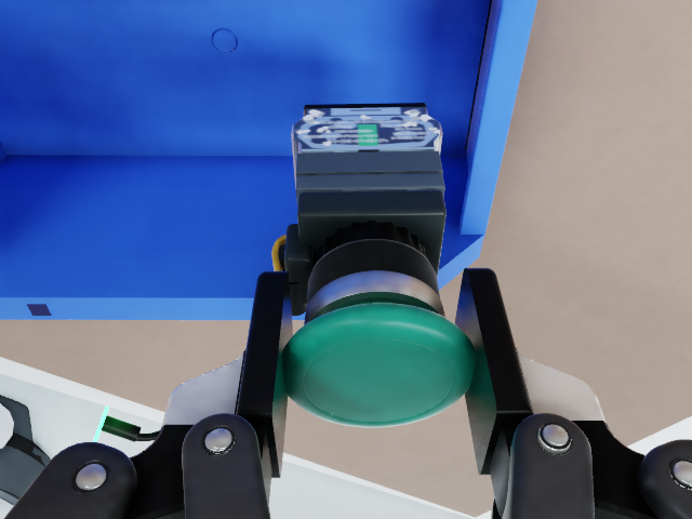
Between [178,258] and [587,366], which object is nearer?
[178,258]

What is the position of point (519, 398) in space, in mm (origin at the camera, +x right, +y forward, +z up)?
(29, 106, -24)

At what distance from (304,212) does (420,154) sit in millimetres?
34

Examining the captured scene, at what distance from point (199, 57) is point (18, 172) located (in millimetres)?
79

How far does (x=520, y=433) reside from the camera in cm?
10.0

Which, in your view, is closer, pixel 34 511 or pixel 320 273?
pixel 34 511

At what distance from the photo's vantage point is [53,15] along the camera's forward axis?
0.192 m

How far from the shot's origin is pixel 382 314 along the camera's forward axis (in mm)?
112

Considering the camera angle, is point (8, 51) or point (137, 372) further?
point (137, 372)

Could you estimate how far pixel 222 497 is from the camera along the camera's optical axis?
91 millimetres

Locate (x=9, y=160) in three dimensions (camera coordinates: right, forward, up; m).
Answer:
(-0.122, 0.227, 0.036)

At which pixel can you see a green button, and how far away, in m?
(375,260), 0.128 m

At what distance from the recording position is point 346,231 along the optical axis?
139 millimetres

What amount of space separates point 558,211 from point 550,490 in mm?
181

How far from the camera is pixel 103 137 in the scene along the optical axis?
22.4 cm

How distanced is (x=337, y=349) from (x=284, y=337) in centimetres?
1.6

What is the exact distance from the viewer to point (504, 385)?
0.108m

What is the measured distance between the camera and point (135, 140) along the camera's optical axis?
0.225 m
